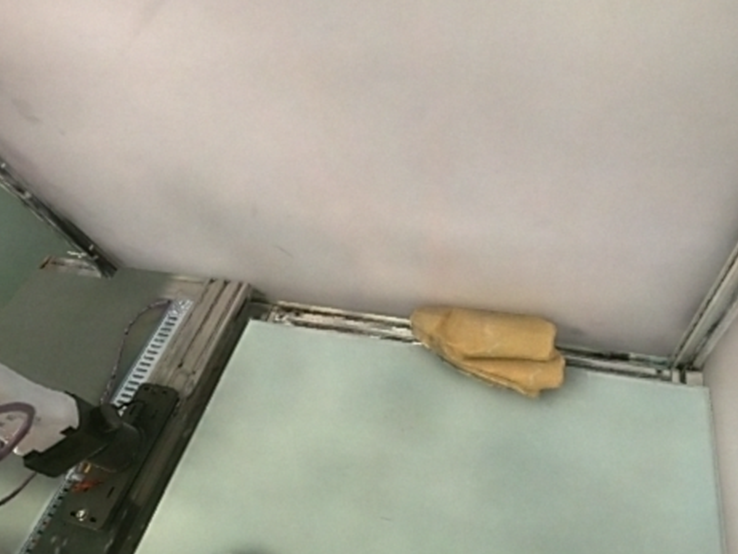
open gripper how much for the tan folded cloth located at (479, 337)?
A: 11 centimeters B: 7 centimeters
A
Range to the tan folded cloth located at (479, 337)?
A: 70 centimeters B: 102 centimeters
A
How long is the tan folded cloth located at (479, 337) from one end to the other?
A: 21 centimeters B: 31 centimeters
A
